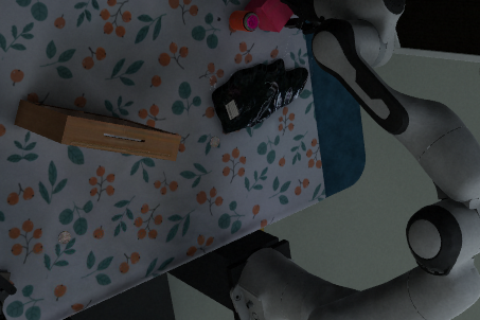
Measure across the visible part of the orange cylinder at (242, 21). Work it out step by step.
True span ≈ 7.0 cm
Edge pixels: (228, 21), (259, 21)
Apparent span = 259 - 228 = 31 px
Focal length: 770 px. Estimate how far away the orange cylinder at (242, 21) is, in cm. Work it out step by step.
Distance = focal length · true span / apparent span = 770 · 7.0 / 31 = 173.9 cm
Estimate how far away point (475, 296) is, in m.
1.368
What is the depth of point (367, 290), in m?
1.506
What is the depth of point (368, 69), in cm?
140.5
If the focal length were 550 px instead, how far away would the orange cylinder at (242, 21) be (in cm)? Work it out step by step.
Distance = focal length · true span / apparent span = 550 · 7.0 / 31 = 124.2 cm
